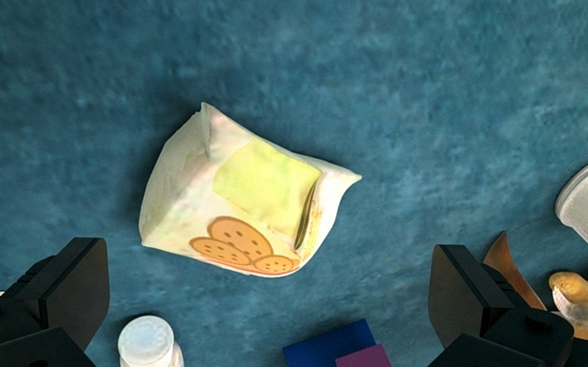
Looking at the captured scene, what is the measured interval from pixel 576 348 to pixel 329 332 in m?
0.337

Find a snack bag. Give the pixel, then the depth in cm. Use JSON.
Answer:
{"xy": [250, 226], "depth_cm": 25.8}

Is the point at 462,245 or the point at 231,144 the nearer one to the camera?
the point at 462,245

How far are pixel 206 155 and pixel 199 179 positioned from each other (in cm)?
1.2

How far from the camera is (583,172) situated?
0.368m

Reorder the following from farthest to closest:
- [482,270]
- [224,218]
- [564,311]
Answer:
[564,311]
[224,218]
[482,270]

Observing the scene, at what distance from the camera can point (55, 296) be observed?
0.113m

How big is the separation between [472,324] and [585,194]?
295 millimetres

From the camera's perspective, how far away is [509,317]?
0.104 metres

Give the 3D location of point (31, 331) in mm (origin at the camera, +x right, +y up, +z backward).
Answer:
(-45, -25, -95)

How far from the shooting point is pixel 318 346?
423 mm

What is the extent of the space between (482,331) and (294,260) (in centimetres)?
17.6

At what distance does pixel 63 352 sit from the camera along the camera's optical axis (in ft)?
0.264

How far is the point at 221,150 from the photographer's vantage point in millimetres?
227

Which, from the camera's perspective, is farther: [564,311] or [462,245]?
[564,311]

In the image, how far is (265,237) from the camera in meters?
0.264

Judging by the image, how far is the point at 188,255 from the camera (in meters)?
0.283

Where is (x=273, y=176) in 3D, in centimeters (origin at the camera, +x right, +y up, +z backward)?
(-0.9, 0.3, -24.6)
